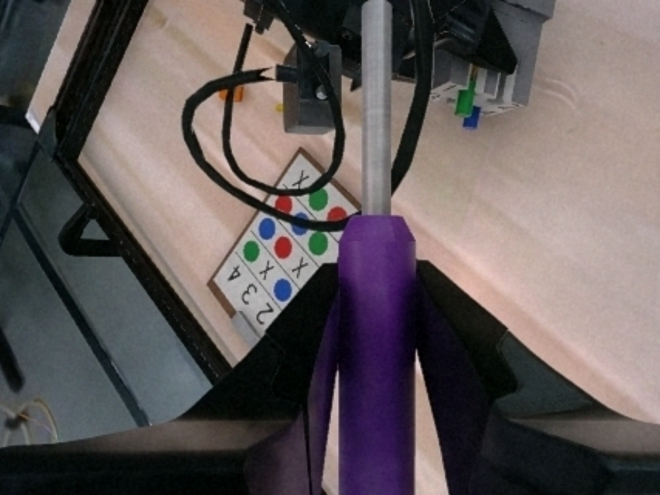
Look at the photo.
Depth difference? the spot at <280, 54> vs. the spot at <447, 174>. 9.9 cm
the spot at <271, 266> further from lens than the green pin @ <466, 96> yes
I'm wondering how far the spot at <161, 200> is from the green pin @ <466, 96>. 40.0 cm
